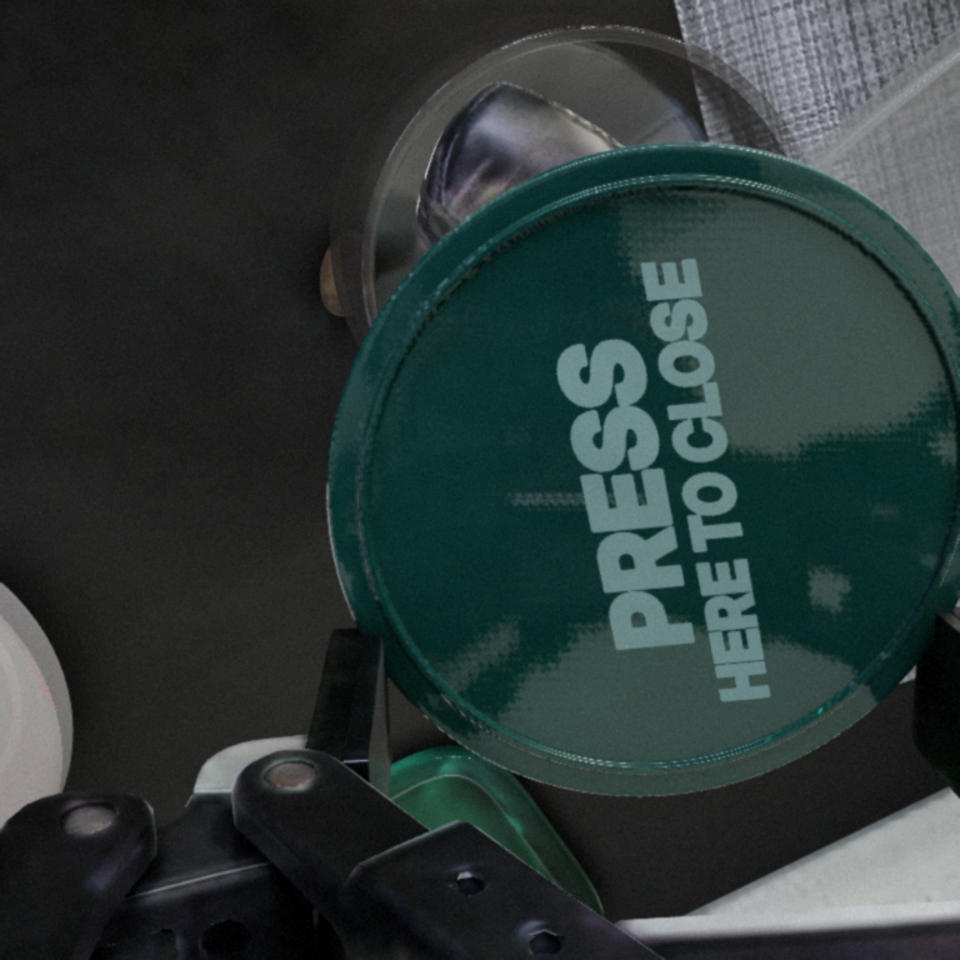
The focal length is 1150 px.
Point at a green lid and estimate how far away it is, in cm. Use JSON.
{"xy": [628, 486], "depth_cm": 14.9}
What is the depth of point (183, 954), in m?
0.11
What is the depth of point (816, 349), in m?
0.14
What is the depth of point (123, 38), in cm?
26.5
